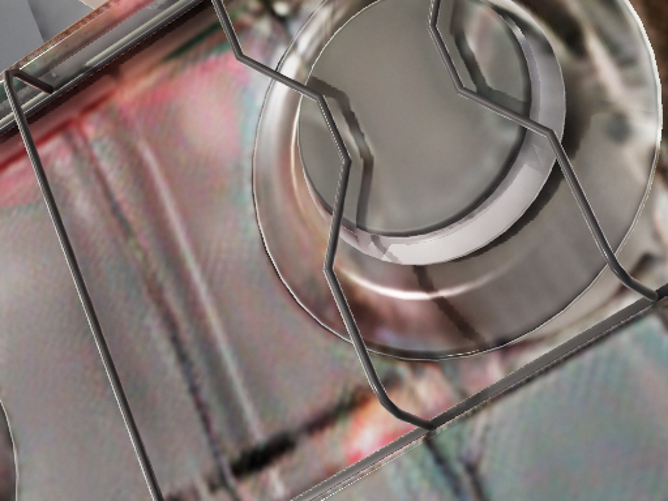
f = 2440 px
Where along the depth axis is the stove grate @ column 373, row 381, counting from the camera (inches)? 28.4 inches.
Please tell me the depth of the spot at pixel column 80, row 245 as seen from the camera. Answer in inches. 32.7 inches.
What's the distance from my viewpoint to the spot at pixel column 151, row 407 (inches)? 31.5 inches.
